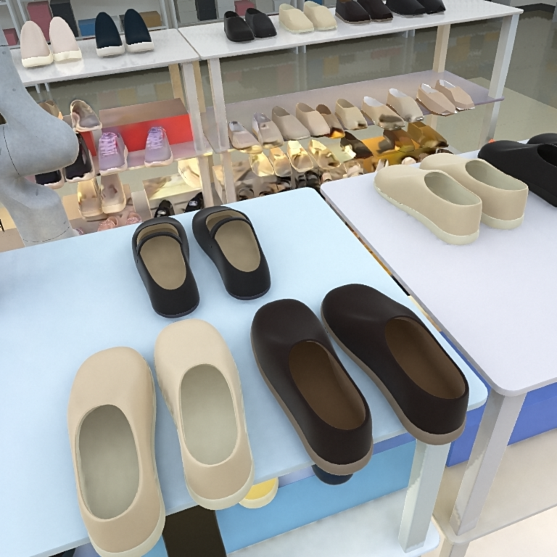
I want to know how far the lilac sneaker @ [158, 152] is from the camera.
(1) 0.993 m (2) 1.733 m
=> 2
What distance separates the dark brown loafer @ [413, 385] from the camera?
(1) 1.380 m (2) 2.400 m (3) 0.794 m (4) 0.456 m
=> 4
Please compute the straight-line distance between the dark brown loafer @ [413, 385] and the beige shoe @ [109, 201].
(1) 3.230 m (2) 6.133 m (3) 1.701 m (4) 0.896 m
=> 3
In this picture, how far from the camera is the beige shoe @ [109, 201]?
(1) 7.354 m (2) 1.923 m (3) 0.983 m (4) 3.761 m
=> 2
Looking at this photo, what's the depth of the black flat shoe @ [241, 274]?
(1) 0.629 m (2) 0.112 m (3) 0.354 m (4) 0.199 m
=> 1
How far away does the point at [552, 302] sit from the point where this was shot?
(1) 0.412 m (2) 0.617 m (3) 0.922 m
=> 2
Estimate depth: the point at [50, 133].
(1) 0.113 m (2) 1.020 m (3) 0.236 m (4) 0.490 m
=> 2
